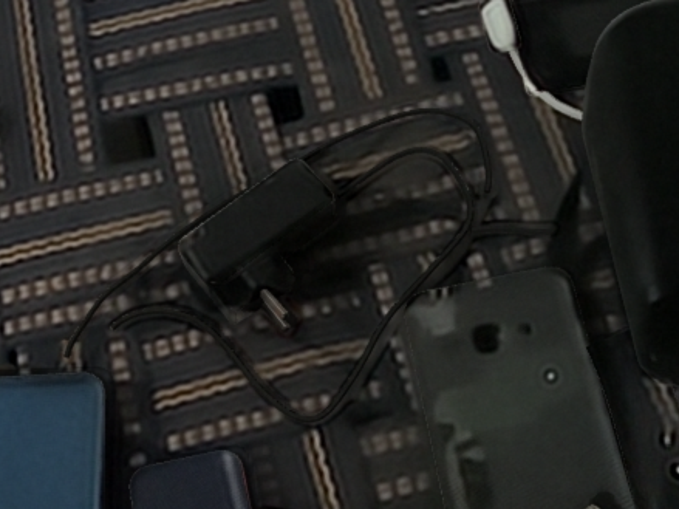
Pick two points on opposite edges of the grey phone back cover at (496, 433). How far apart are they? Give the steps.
Actual size ≈ 6.8 cm
Edge pixels: (431, 447), (607, 411)
Size in the image = sqrt((607 - 431)^2 + (447 - 411)^2) = 180 px
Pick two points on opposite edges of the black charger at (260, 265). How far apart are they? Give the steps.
Actual size ≈ 6.4 cm
Edge pixels: (213, 300), (335, 211)
Size in the image = sqrt((335 - 213)^2 + (300 - 211)^2) = 151 px
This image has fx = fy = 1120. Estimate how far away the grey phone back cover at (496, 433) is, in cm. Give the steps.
Depth = focal length * actual size / size in the image = 1120 * 6.8 / 180 = 42.3 cm
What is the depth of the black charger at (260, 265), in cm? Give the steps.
Depth = focal length * actual size / size in the image = 1120 * 6.4 / 151 = 47.5 cm
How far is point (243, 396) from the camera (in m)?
0.45
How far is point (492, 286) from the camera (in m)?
0.45
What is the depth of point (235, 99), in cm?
50.9
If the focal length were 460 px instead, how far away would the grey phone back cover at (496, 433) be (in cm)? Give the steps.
Depth = focal length * actual size / size in the image = 460 * 6.8 / 180 = 17.4 cm
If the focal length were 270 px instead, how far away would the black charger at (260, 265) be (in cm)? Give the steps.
Depth = focal length * actual size / size in the image = 270 * 6.4 / 151 = 11.4 cm
